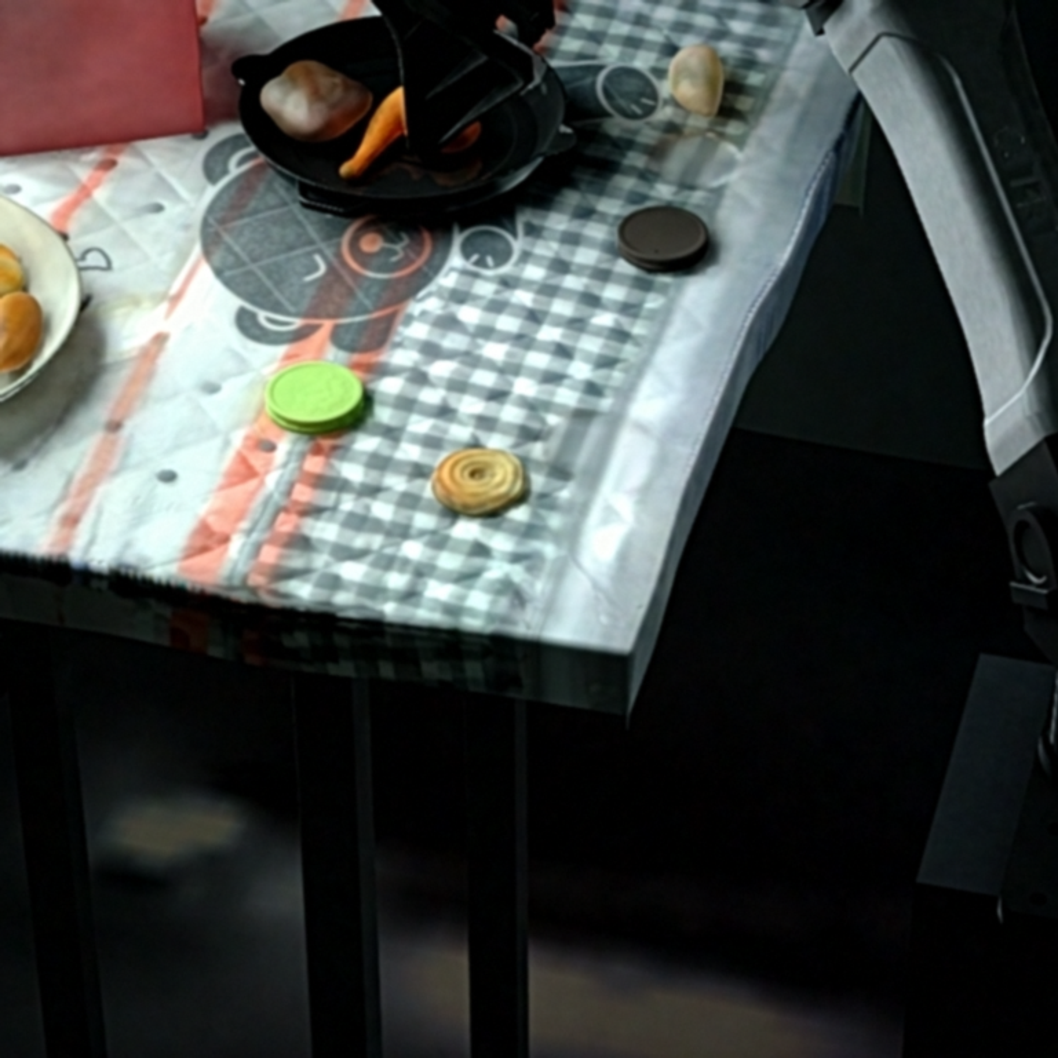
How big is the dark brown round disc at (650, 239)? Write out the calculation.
Real size: about 4.2 cm
Endpoints: (617, 239), (707, 239)
Size in the image = 707 - 617 = 90 px
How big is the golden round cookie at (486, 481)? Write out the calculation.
Real size: about 4.1 cm
Endpoints: (431, 486), (525, 478)
Size in the image = sqrt((525 - 431)^2 + (486 - 478)^2) = 94 px
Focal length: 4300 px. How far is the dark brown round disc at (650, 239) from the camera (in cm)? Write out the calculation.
Distance from the camera = focal length * real size / size in the image = 4300 * 4.2 / 90 = 200.7 cm
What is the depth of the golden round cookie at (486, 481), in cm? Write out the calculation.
Distance from the camera = focal length * real size / size in the image = 4300 * 4.1 / 94 = 187.6 cm
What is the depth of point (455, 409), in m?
1.901
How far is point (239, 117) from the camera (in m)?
2.073
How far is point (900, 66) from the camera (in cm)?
166.4
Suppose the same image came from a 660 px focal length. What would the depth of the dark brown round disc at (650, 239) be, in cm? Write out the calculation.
Distance from the camera = focal length * real size / size in the image = 660 * 4.2 / 90 = 30.8 cm
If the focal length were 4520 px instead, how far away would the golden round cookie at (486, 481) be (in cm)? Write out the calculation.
Distance from the camera = focal length * real size / size in the image = 4520 * 4.1 / 94 = 197.1 cm
